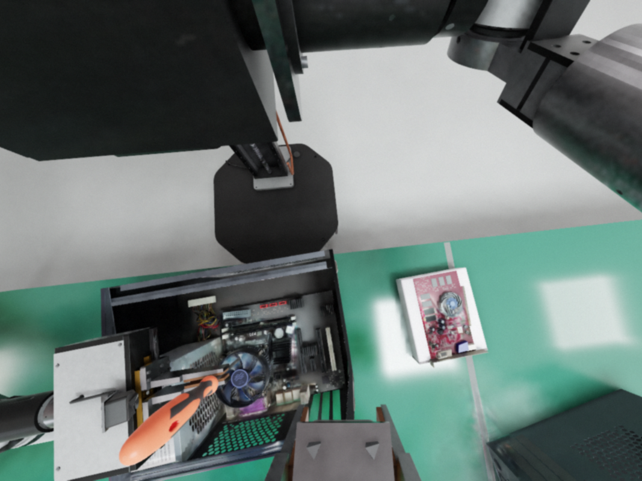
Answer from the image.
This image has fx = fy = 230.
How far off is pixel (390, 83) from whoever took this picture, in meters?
1.43 meters

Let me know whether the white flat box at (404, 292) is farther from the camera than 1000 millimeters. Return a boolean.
false

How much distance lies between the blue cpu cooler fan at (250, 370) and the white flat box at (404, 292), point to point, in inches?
13 inches

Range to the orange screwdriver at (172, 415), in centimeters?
20 centimeters

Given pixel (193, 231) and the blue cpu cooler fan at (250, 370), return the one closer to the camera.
the blue cpu cooler fan at (250, 370)

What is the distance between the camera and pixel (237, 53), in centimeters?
21 centimeters

